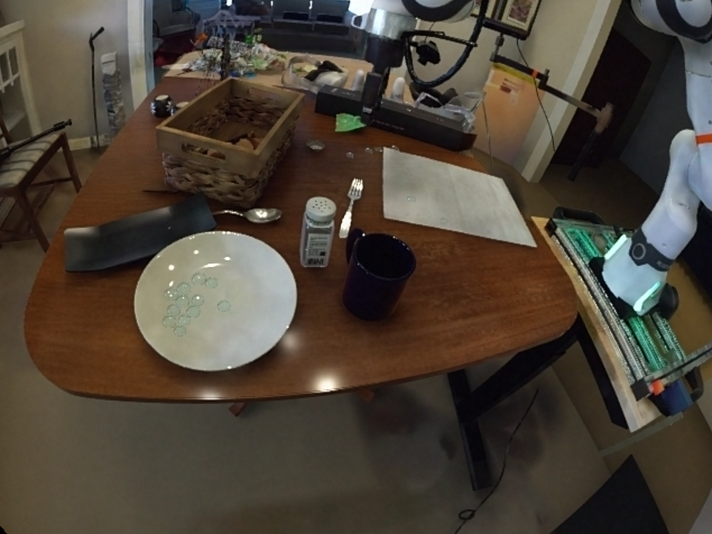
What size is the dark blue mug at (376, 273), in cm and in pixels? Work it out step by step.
Physical size: about 12.0 cm
Edge pixels: (366, 320), (385, 233)
Apparent size = sqrt((385 - 366)^2 + (320 - 233)^2) = 89 px
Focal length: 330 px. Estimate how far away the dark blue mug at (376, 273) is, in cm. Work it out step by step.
Depth = focal length * physical size / apparent size = 330 * 12.0 / 89 = 44.5 cm
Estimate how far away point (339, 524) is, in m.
0.728
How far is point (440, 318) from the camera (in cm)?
47.0
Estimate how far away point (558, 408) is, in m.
1.157
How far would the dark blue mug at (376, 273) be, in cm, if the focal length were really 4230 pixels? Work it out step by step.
Depth = focal length * physical size / apparent size = 4230 * 12.0 / 89 = 570.3 cm
